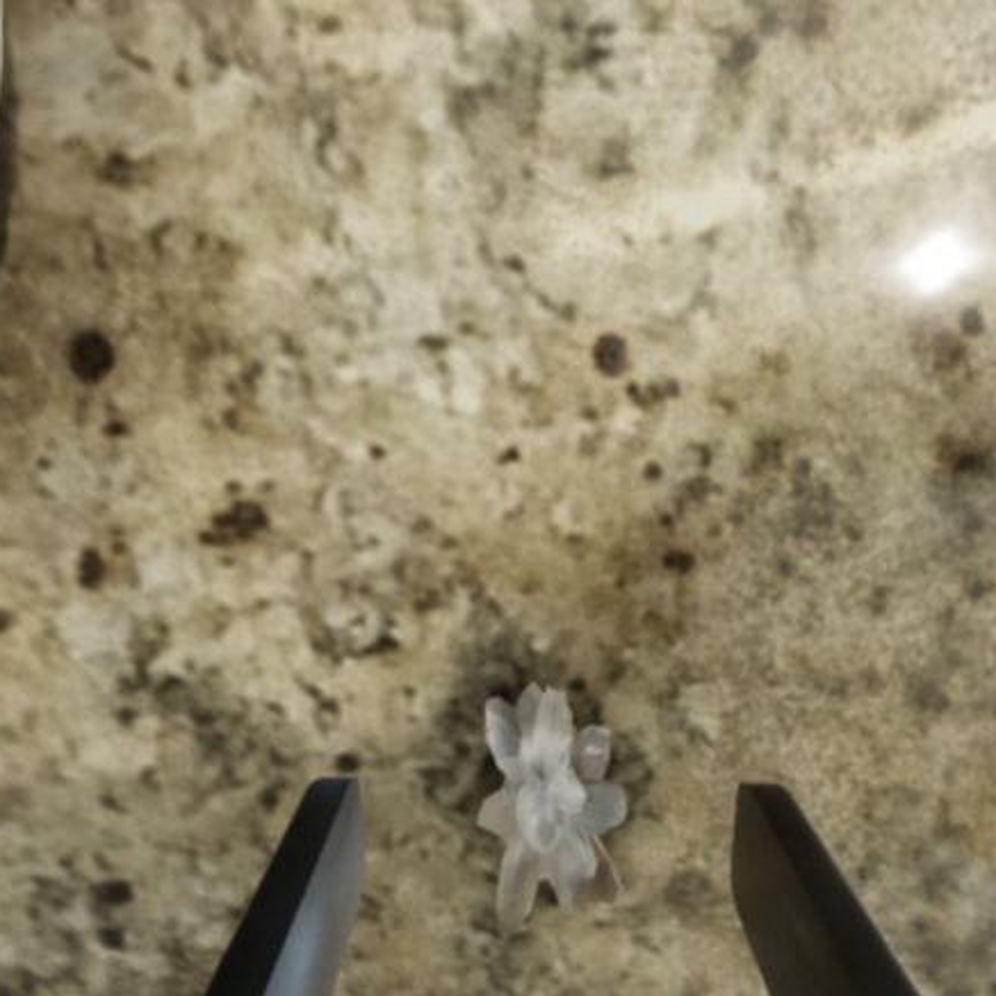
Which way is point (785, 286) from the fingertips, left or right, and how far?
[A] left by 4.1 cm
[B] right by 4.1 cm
B
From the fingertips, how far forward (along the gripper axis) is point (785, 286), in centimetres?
1.6 cm
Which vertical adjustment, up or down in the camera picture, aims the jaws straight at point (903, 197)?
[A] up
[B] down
A
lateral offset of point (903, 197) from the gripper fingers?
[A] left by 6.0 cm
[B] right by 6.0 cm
B
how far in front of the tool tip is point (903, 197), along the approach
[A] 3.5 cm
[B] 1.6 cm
B
